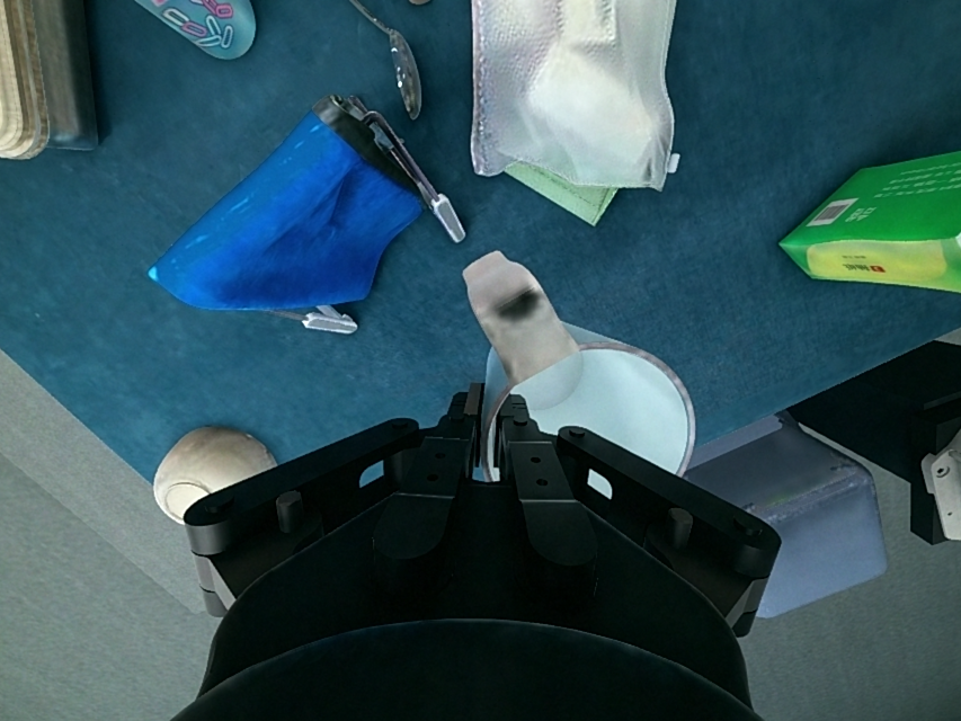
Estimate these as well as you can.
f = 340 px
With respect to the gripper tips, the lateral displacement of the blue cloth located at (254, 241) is 12.7 centimeters left.
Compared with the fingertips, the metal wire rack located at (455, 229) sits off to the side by 3.2 centimeters left.
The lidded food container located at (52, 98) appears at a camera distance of 24.7 centimeters.
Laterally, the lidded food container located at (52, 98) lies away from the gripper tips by 32.1 centimeters left.
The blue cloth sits 18.2 centimeters from the camera.
